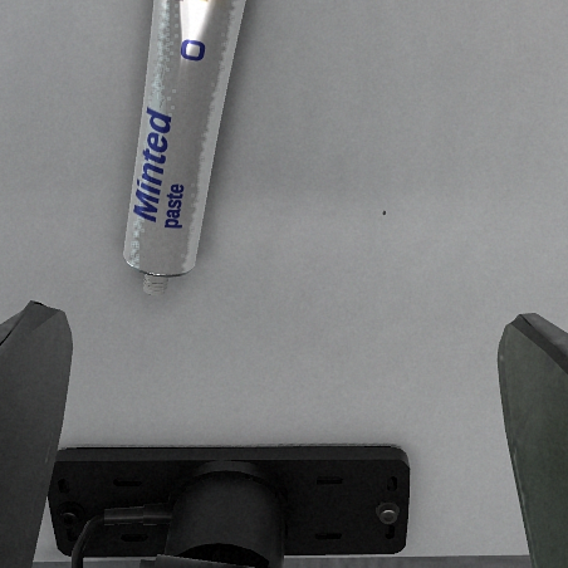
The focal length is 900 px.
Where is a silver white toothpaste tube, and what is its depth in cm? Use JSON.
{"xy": [185, 5], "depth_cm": 36.4}
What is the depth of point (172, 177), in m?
0.391
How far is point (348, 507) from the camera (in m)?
0.501
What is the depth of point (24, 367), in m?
0.122
